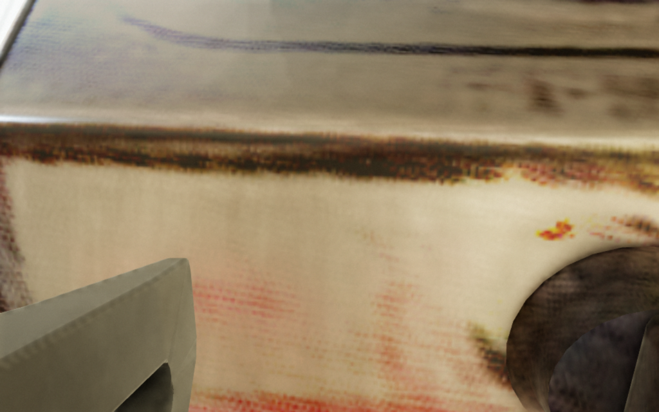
Is pixel x=337, y=137 in front of pixel x=69, y=21, as seen from the camera? (yes/no)
Yes
Estimate depth: pixel x=576, y=84. In inches, please.
Roughly 6.4 in.
How far into the scene is pixel x=214, y=272, counting from the camera? In inches, please.
Depth: 6.6 in.
Give me the range from the camera to pixel x=627, y=263. In inches, please.
About 6.1 in.
Find the distance between pixel x=87, y=205 and the camera. In inches, please.
That's 6.4 in.
